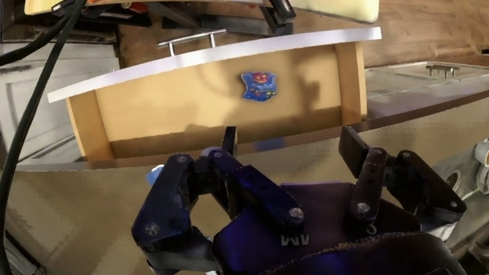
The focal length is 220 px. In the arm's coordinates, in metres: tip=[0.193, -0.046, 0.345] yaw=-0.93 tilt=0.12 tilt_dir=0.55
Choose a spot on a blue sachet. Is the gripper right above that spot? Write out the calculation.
Blue sachet: at (254, 81)
Where the gripper would land: (265, 89)
Gap right in the picture ≈ -0.019 m
Gap up in the picture ≈ 0.014 m
Picture right, in the arm's axes = (cos(yaw), sin(yaw)) = (cos(-0.93), sin(-0.93)) = (0.598, -0.802)
Picture up, in the arm's axes = (-sin(yaw), cos(yaw)) = (0.802, 0.598)
Move = gap right × picture right + gap up × picture up = -0.019 × (0.598, -0.802) + 0.014 × (0.802, 0.598) = (0.000, 0.024) m
New position = tip + move = (0.193, -0.046) + (0.000, 0.024) = (0.193, -0.022) m
Distance to move = √(0.000² + 0.024²) = 0.024 m
Lined up (within 0.02 m)? 0.024 ≥ 0.02, so no
